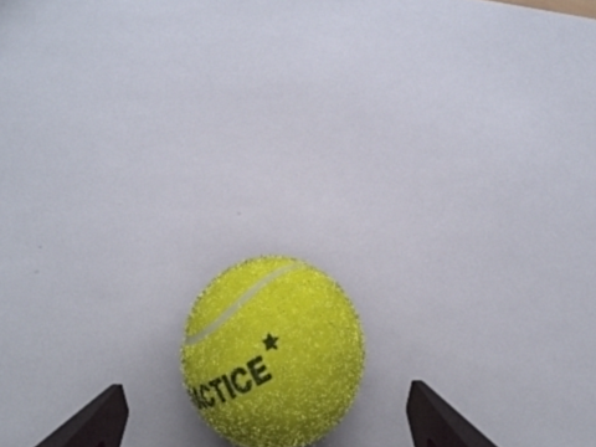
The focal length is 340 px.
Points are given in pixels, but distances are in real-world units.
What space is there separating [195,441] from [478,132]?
0.805 feet

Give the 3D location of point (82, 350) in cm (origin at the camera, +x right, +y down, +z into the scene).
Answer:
(-10.1, 5.9, 15.2)

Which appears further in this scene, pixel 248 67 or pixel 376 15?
pixel 376 15

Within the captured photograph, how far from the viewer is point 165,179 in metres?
0.207

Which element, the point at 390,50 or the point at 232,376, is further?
the point at 390,50

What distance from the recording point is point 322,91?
0.841 ft

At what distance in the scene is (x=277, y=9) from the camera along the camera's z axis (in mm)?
317

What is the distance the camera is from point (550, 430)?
0.483 ft

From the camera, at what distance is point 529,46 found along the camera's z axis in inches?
11.64

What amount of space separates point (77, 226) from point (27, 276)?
3.5 centimetres

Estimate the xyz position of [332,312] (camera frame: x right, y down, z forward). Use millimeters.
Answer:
(10, 28, 108)

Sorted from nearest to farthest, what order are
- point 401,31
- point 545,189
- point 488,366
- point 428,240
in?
1. point 488,366
2. point 428,240
3. point 545,189
4. point 401,31

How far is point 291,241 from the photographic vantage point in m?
0.188

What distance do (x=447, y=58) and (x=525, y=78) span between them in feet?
0.194

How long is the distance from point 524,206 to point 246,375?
192 mm

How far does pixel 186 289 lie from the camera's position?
17.0 cm

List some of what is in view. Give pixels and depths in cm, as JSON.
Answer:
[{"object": "yellow tennis ball", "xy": [299, 380], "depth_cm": 9.6}]

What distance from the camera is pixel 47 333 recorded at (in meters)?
0.155
